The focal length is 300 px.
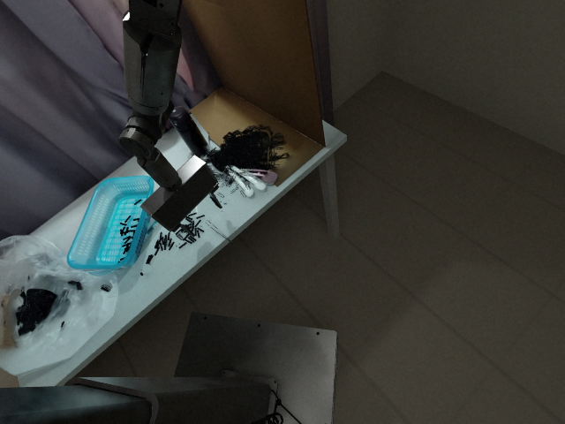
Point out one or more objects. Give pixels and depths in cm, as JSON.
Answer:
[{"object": "black thermos bottle", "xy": [195, 138], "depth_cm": 93.0}, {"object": "blue plastic basket", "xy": [98, 221], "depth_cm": 91.0}, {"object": "cardboard sheet", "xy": [258, 52], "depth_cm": 79.4}]

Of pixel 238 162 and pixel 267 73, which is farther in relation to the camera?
pixel 238 162

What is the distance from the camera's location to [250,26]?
73.6 cm

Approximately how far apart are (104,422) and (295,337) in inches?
29.08

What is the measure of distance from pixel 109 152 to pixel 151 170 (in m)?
0.582

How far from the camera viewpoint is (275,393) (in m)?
0.905

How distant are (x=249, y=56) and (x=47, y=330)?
36.06 inches

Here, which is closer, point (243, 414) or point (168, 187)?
point (168, 187)

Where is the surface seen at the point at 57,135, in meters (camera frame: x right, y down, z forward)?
(-0.664, -0.226, 0.886)

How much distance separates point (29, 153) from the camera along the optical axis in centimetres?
88.5

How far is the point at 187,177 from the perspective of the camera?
2.162 feet

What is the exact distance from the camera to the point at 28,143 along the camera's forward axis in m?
0.862

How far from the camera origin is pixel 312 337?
0.971 m

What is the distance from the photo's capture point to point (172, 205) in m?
0.658

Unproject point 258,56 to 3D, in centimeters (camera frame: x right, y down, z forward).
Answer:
(-6.5, -41.9, 80.6)

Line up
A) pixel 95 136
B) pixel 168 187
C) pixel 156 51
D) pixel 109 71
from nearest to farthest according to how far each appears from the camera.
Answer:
pixel 156 51
pixel 168 187
pixel 109 71
pixel 95 136

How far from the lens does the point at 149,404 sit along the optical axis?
0.382 m

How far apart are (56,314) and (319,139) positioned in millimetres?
862
